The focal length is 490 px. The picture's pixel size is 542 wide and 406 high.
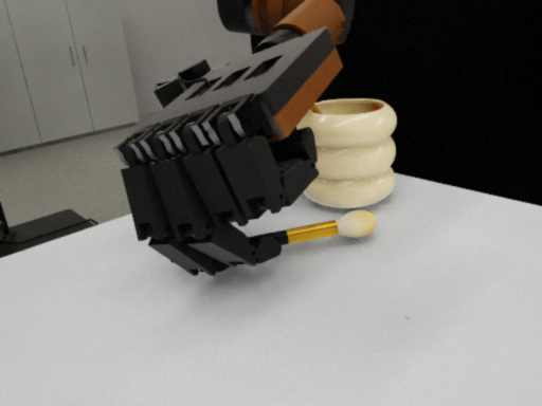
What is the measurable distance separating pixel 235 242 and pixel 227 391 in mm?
109

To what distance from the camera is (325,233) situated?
0.433 m

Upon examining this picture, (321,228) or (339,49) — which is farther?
(339,49)

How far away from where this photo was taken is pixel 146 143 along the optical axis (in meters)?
0.327

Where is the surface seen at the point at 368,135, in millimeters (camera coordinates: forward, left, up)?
(477, -95, 66)

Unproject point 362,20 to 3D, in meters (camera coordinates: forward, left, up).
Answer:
(1.836, -0.344, 0.685)

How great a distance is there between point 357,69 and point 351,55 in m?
0.057

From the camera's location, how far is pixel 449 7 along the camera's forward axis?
158.6 centimetres

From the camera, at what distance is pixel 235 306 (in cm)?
36.5

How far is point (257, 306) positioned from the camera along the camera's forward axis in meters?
0.363

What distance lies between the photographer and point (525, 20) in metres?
1.425

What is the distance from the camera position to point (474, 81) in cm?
157.8

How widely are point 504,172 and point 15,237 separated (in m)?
1.461

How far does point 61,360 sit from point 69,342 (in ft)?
0.062

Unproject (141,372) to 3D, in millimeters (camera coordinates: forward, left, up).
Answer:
(305, 81, -106)

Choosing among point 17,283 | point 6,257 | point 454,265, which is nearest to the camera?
point 454,265

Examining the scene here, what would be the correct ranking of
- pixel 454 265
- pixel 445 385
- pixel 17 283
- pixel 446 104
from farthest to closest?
pixel 446 104
pixel 17 283
pixel 454 265
pixel 445 385

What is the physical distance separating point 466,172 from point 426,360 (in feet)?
5.117

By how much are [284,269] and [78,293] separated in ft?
0.556

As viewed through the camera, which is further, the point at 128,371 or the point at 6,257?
the point at 6,257

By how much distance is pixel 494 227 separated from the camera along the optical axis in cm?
44.9

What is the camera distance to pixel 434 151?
180.4 centimetres

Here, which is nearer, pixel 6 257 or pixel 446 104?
pixel 6 257
